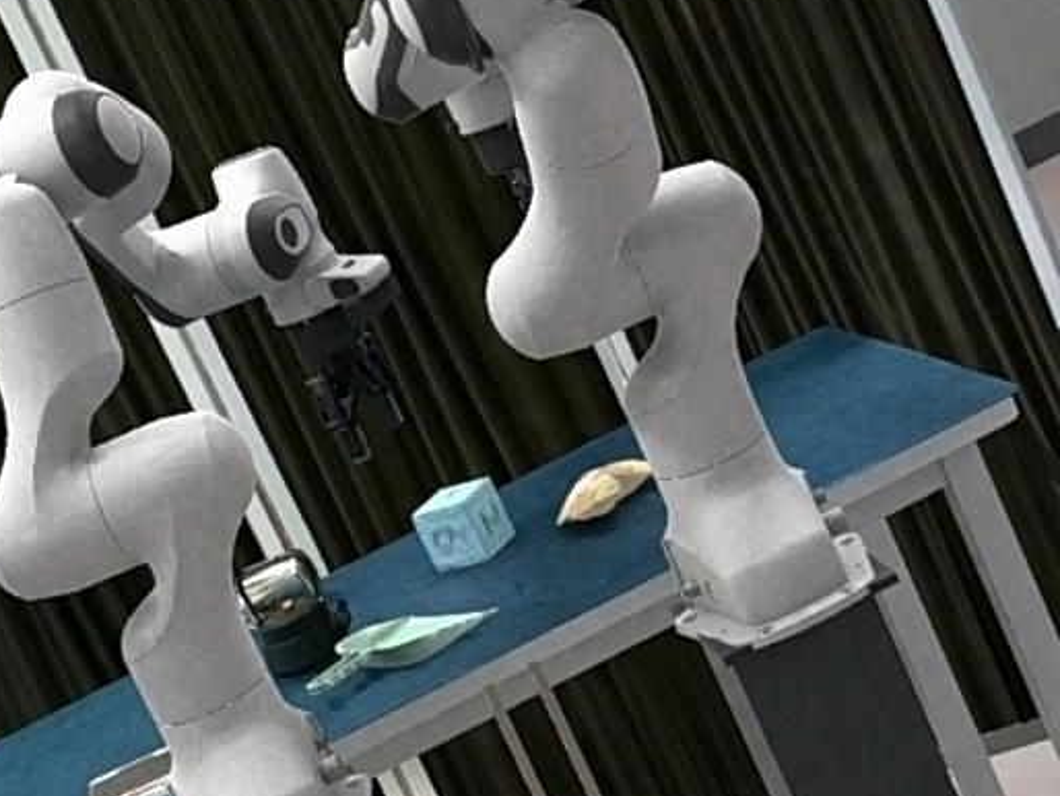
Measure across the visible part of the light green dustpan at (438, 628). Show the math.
Real size ≈ 17.1 cm
Edge pixels: (338, 662), (498, 609)
Size in the image = sqrt((498 - 338)^2 + (662 - 609)^2) = 169 px
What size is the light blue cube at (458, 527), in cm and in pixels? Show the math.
Real size ≈ 9.3 cm
Edge pixels: (425, 543), (502, 507)
Size in the image = sqrt((502 - 425)^2 + (543 - 507)^2) = 85 px
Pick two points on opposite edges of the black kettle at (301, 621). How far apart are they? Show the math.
Real size ≈ 12.8 cm
Edge pixels: (276, 554), (320, 670)
Size in the image = sqrt((320 - 276)^2 + (670 - 554)^2) = 124 px
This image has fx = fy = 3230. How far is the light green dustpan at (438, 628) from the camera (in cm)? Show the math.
Depth = focal length * real size / size in the image = 3230 * 17.1 / 169 = 326.8 cm
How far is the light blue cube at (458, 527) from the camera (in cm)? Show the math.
Depth = focal length * real size / size in the image = 3230 * 9.3 / 85 = 353.4 cm
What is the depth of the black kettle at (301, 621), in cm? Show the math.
Depth = focal length * real size / size in the image = 3230 * 12.8 / 124 = 333.4 cm
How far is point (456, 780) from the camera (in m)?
3.990
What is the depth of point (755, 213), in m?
2.862
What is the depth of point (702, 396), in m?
2.861
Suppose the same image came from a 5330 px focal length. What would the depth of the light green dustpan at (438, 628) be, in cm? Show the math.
Depth = focal length * real size / size in the image = 5330 * 17.1 / 169 = 539.3 cm
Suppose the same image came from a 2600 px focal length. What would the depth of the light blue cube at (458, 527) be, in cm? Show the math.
Depth = focal length * real size / size in the image = 2600 * 9.3 / 85 = 284.5 cm
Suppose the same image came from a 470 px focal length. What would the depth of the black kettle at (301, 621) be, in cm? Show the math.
Depth = focal length * real size / size in the image = 470 * 12.8 / 124 = 48.5 cm
